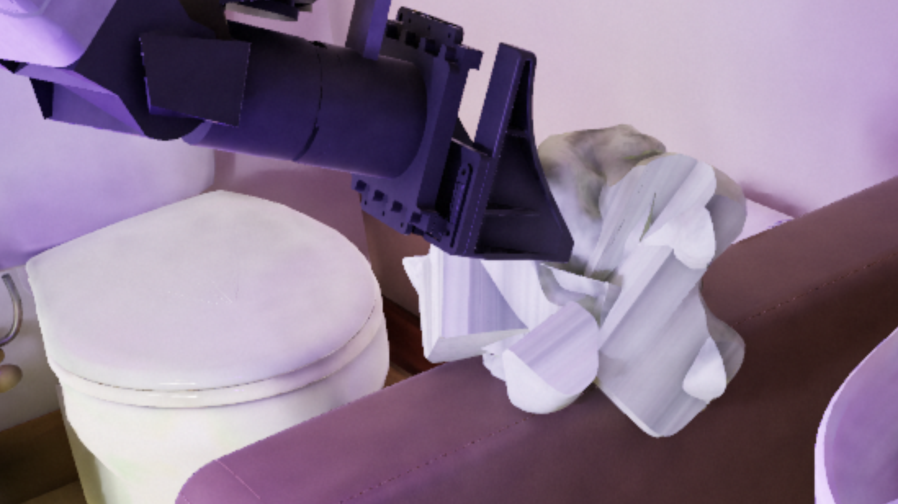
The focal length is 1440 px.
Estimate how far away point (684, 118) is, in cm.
149.4
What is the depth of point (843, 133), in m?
1.31
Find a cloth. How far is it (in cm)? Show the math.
Position in the image: (592, 323)
Endpoints: (522, 410), (657, 140)
Span in the image = sqrt((657 - 522)^2 + (410 - 140)^2) = 302 px
Actual span: about 16.8 cm
Distance from the camera = focal length * actual span / span in the image = 1440 * 16.8 / 302 = 80.1 cm
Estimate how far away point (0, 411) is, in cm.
204.9
